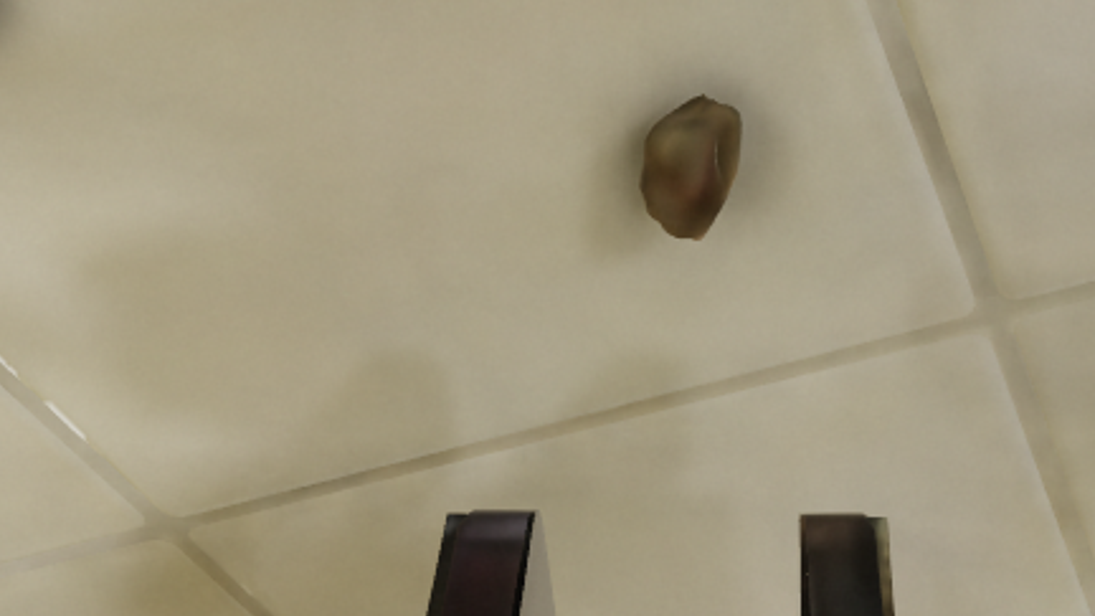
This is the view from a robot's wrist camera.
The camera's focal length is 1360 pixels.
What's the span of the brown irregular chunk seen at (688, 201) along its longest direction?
roughly 0.014 m
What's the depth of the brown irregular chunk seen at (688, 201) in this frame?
roughly 0.133 m
